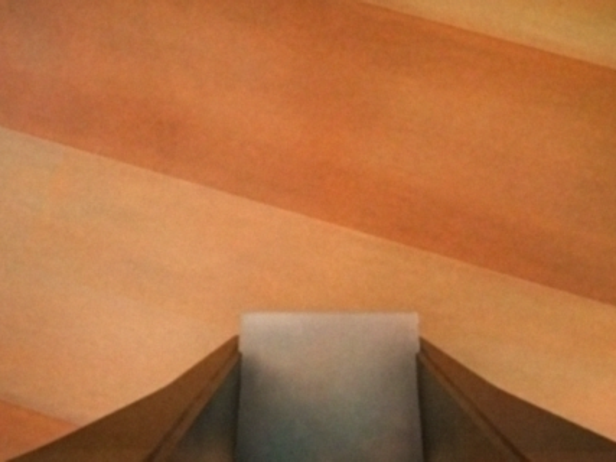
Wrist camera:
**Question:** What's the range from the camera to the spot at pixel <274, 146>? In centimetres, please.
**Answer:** 17.5 cm.

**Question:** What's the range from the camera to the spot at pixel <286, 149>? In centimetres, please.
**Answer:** 17.4 cm.

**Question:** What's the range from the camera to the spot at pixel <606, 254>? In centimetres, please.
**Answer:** 16.6 cm.

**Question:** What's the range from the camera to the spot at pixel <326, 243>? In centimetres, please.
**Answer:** 16.8 cm.

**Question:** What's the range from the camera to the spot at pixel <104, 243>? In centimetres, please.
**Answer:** 16.8 cm.

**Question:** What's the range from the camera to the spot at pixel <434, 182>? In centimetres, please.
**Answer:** 17.2 cm.

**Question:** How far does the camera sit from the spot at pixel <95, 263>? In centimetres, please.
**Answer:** 16.7 cm.

